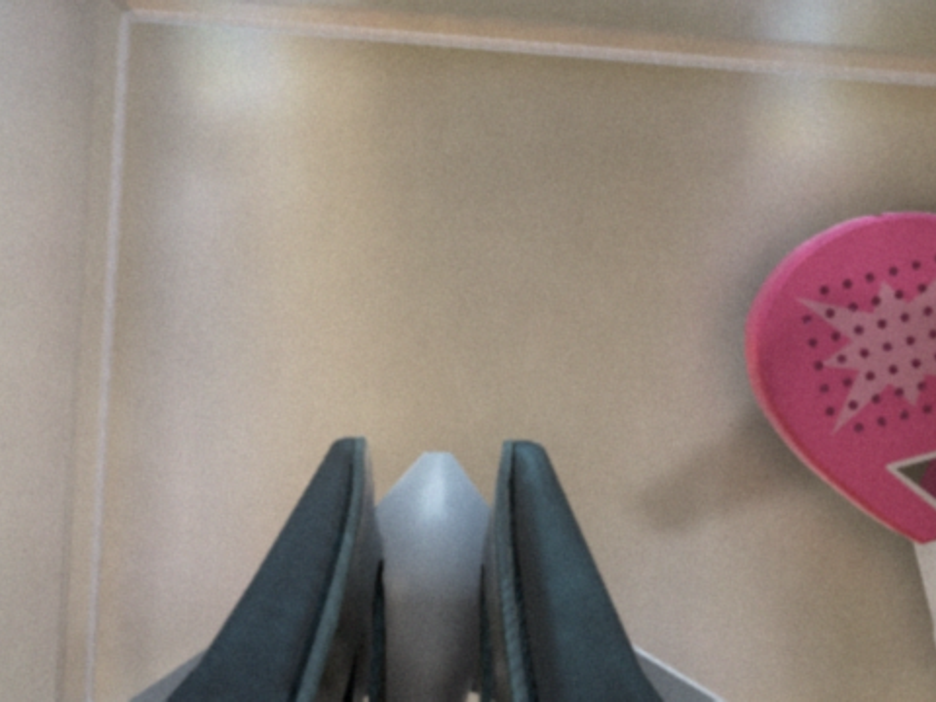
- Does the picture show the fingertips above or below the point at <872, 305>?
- Below
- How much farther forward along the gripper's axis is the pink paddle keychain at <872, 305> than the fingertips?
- About 47 millimeters
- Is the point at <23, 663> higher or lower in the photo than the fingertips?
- Lower
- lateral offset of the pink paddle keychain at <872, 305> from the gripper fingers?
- 65 millimeters to the right
